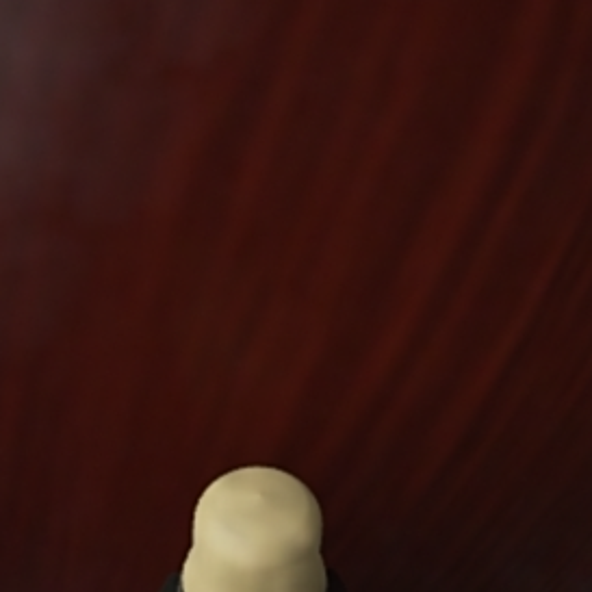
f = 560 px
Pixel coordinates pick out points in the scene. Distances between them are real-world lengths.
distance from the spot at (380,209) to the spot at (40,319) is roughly 58 mm
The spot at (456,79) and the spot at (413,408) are 58 mm apart.
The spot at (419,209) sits 86 mm from the camera.
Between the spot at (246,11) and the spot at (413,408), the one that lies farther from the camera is the spot at (413,408).
